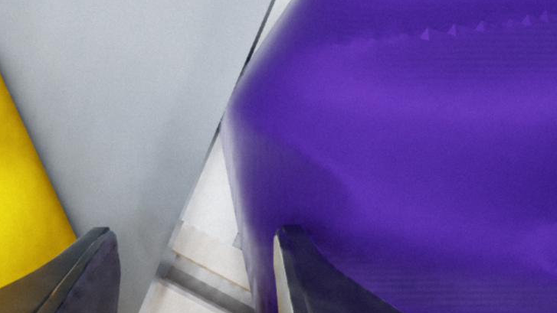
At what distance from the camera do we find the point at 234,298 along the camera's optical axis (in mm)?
207

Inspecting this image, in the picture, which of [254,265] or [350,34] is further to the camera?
[254,265]

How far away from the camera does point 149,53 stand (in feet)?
0.586

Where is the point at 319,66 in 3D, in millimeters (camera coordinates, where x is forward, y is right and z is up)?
(168, 9, 19)

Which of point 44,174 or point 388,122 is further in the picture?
point 44,174

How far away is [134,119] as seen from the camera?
18.3cm

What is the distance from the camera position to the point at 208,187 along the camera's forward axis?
0.188m

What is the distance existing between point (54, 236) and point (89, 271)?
0.049m

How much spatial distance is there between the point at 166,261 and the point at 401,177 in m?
0.066

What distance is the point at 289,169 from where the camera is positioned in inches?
6.91

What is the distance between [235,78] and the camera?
0.575 ft

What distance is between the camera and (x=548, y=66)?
15.8cm

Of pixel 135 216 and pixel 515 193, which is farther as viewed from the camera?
pixel 135 216

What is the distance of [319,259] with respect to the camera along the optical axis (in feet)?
0.473

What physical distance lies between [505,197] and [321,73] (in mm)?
46

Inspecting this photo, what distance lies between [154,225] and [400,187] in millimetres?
60

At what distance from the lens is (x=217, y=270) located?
0.643ft

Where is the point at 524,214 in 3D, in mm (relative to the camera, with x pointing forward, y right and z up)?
(165, 51, -12)

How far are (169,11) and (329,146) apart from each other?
4.7cm

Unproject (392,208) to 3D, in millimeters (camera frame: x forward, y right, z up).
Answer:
(171, 25, -11)

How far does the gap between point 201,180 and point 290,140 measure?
27mm
